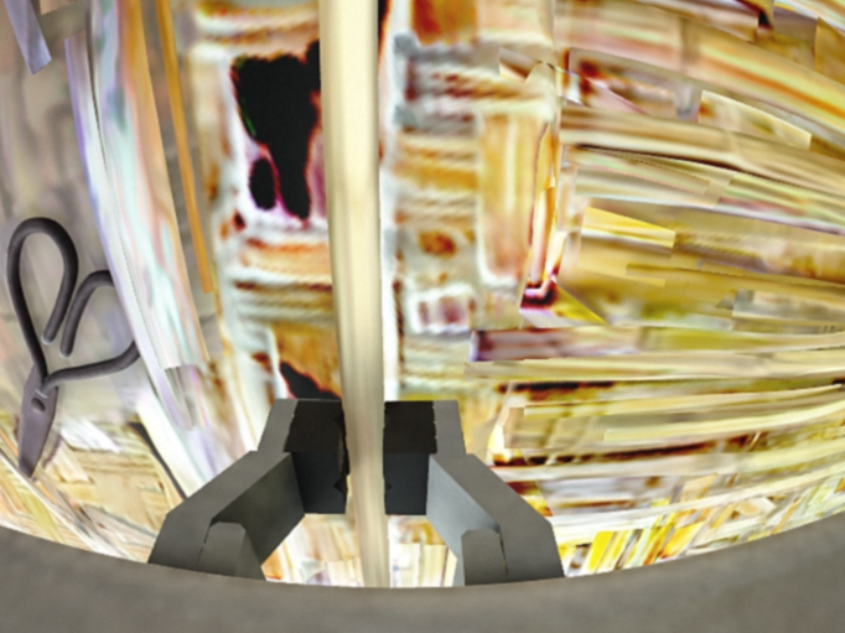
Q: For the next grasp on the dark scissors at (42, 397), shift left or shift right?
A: Left.
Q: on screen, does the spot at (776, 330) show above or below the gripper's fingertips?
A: Above.
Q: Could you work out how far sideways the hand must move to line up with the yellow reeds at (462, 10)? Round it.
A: Right by 2 centimeters.
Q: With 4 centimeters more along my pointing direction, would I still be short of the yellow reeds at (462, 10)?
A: Yep.
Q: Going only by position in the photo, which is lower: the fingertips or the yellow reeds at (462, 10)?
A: The fingertips.
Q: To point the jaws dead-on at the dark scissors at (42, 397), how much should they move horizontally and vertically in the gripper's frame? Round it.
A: Left by 15 centimeters, then down by 4 centimeters.
